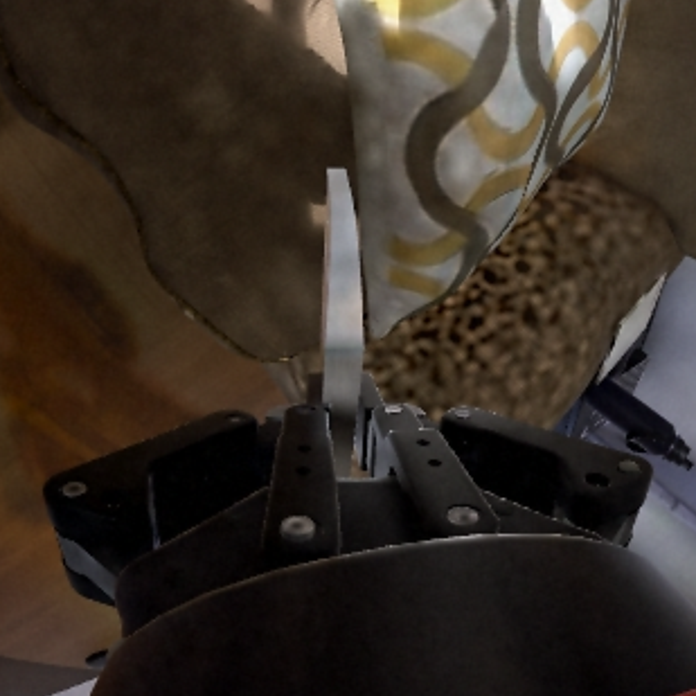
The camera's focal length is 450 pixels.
Q1. Pixel (334, 251) closer than 10 centimetres to the fingertips?
A1. yep

Q2. Pixel (219, 244) closer than 20 centimetres to the fingertips?
A2. nope

